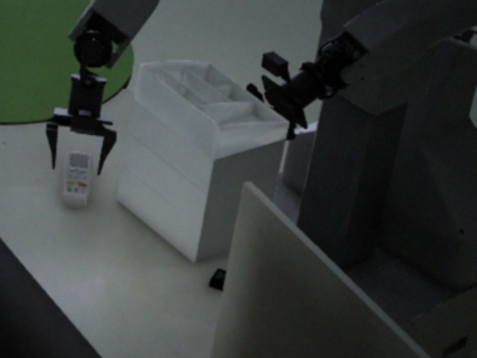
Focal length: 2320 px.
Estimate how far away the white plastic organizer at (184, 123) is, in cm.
402.0
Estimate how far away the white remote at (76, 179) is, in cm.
403.9
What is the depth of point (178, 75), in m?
3.921
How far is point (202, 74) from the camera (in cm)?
395.8
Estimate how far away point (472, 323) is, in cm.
459.5
